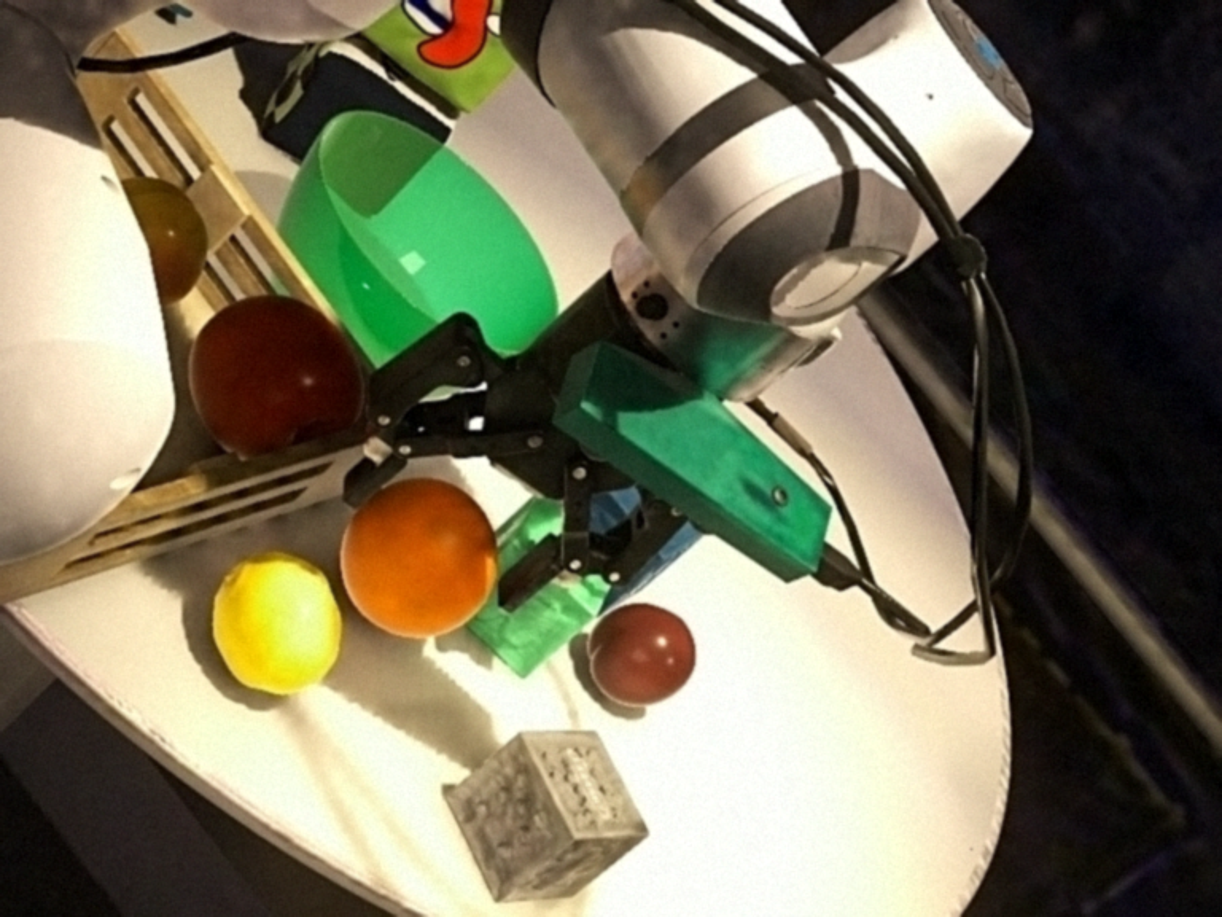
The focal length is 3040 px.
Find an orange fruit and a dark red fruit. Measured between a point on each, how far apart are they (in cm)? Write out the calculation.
Orange fruit: at (433, 586), depth ≈ 135.2 cm
Dark red fruit: at (656, 667), depth ≈ 146.4 cm
Difference across the image ≈ 11.0 cm
Depth difference = 146.4 − 135.2 = 11.2 cm
Straight-line distance = √(difference across the image² + depth difference²) = √(11.0² + 11.2²) = 15.7 cm
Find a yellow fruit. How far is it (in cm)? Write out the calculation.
Location: (296, 613)
Edges: (276, 552), (276, 693)
Span in pixels = 693 − 552 = 141 px
Real span ≈ 5.9 cm
Distance = focal length × real span / span in pixels = 3040 × 5.9 / 141 = 127.2 cm
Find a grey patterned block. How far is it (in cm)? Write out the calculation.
Location: (513, 799)
Edges: (471, 853), (620, 775)
Span in pixels = √((620 − 471)² + (853 − 775)²) = 168 px
Real span ≈ 7.5 cm
Distance = focal length × real span / span in pixels = 3040 × 7.5 / 168 = 135.7 cm
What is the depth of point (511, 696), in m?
1.434
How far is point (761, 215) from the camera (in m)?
1.130
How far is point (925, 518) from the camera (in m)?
1.869
